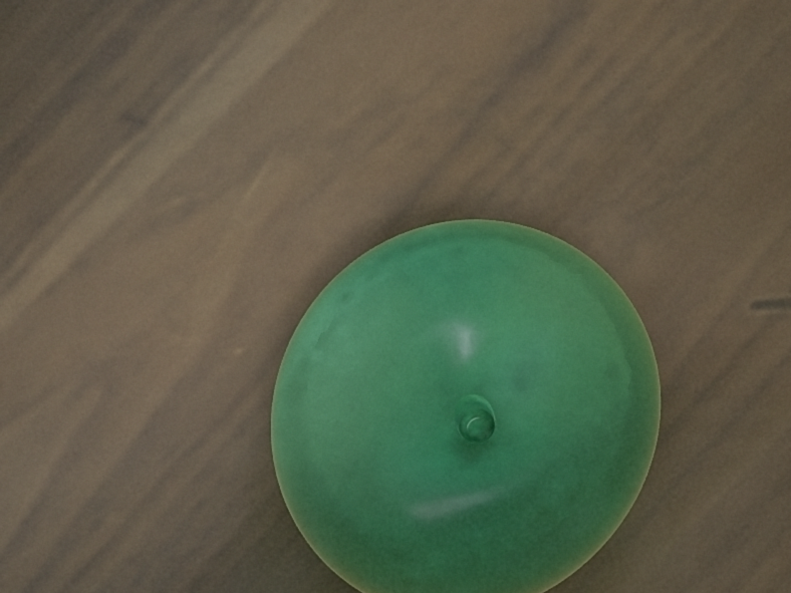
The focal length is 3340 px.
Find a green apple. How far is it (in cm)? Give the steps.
Position in the image: (427, 440)
Edge pixels: (321, 559), (607, 273)
Size in pixels = √((607 − 321)² + (559 − 273)²) = 404 px
Real size ≈ 7.2 cm
Depth = focal length × real size / size in pixels = 3340 × 7.2 / 404 = 59.5 cm
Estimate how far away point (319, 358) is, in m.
0.59
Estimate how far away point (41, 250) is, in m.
0.66
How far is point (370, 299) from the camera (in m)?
0.59
